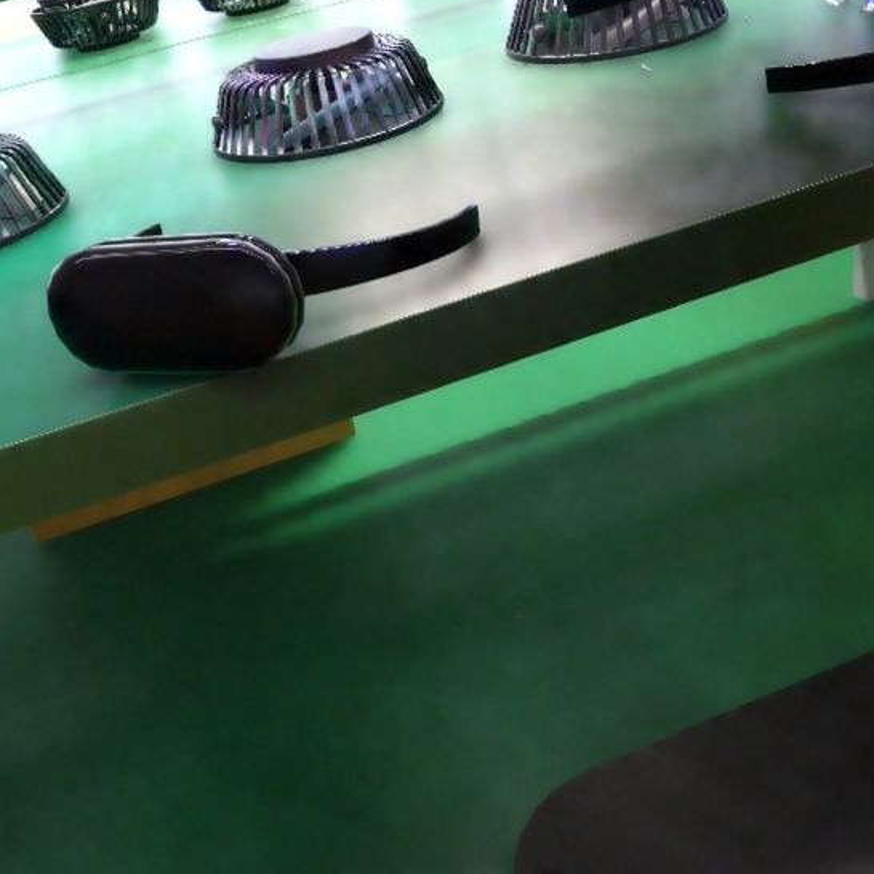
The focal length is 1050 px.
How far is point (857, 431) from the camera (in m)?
1.532
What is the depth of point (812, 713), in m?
0.607
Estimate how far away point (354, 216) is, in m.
0.493
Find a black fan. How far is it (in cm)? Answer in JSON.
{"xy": [98, 37], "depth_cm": 114.3}
